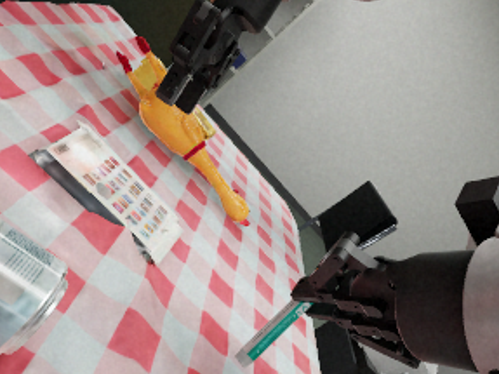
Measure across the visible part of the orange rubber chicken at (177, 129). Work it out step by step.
Physical size ≈ 29.4 cm
Edges: (123, 69), (250, 208)
Apparent size = √((250 − 123)² + (208 − 69)²) = 188 px
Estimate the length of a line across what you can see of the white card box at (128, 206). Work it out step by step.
Physical size ≈ 15.2 cm
Edges: (58, 140), (171, 246)
Apparent size = √((171 − 58)² + (246 − 140)²) = 155 px
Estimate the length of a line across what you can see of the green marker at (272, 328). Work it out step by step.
Physical size ≈ 7.4 cm
Edges: (240, 362), (299, 302)
Apparent size = √((299 − 240)² + (362 − 302)²) = 84 px
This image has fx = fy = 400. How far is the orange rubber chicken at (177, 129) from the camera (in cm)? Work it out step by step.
Distance from the camera = focal length × physical size ÷ apparent size = 400 × 29.4 ÷ 188 = 62.6 cm
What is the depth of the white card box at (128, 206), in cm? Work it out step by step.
Distance from the camera = focal length × physical size ÷ apparent size = 400 × 15.2 ÷ 155 = 39.2 cm
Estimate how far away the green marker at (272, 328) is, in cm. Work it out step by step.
Distance from the camera = focal length × physical size ÷ apparent size = 400 × 7.4 ÷ 84 = 35.2 cm
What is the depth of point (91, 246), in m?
0.354
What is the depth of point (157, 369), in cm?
31.7
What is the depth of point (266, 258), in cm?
67.3
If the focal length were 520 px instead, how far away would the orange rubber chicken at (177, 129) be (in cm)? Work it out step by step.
Distance from the camera = focal length × physical size ÷ apparent size = 520 × 29.4 ÷ 188 = 81.3 cm
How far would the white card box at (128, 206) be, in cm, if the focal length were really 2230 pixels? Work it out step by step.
Distance from the camera = focal length × physical size ÷ apparent size = 2230 × 15.2 ÷ 155 = 218.7 cm
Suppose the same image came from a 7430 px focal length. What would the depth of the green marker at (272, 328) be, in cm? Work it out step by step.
Distance from the camera = focal length × physical size ÷ apparent size = 7430 × 7.4 ÷ 84 = 654.5 cm
